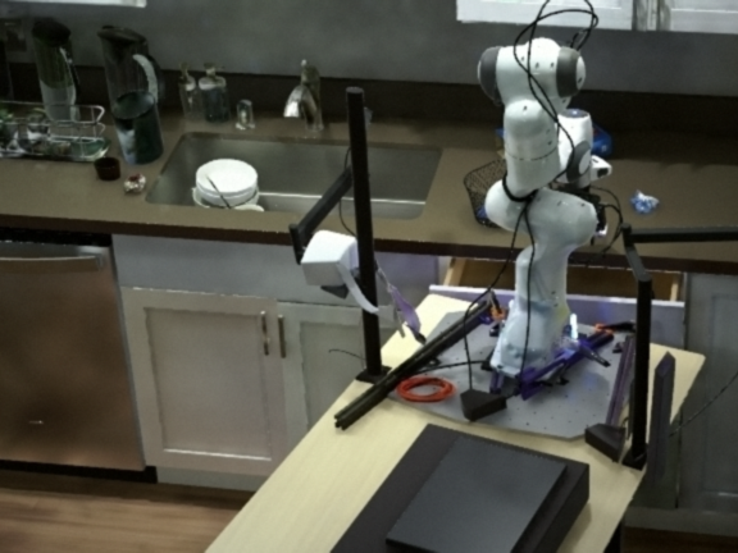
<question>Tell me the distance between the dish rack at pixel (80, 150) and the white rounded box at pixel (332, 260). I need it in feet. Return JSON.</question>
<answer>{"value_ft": 4.2}</answer>
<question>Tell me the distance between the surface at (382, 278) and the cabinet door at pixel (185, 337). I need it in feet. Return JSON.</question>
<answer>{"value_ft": 3.3}</answer>
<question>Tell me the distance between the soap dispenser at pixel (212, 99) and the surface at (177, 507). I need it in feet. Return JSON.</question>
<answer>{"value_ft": 3.7}</answer>
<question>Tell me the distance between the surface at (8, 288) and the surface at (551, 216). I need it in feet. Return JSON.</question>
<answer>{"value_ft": 5.4}</answer>
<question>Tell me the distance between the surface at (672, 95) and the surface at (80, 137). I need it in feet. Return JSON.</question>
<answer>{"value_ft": 5.1}</answer>
